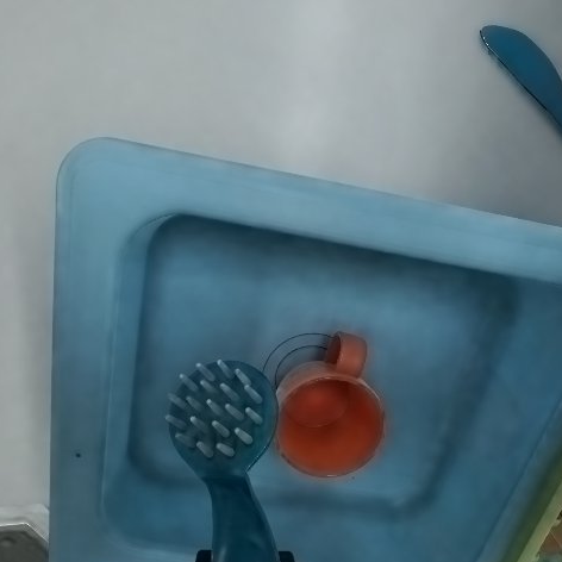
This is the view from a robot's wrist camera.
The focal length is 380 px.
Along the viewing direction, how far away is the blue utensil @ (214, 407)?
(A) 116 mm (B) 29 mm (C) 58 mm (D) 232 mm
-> A
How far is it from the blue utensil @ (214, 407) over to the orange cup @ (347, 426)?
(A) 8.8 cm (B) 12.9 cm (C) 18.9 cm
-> B
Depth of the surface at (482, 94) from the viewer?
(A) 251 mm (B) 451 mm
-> A
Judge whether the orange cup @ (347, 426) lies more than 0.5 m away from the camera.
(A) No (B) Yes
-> A
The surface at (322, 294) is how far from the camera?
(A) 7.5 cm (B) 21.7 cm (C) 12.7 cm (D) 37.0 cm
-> B
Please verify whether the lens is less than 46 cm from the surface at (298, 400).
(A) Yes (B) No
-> A
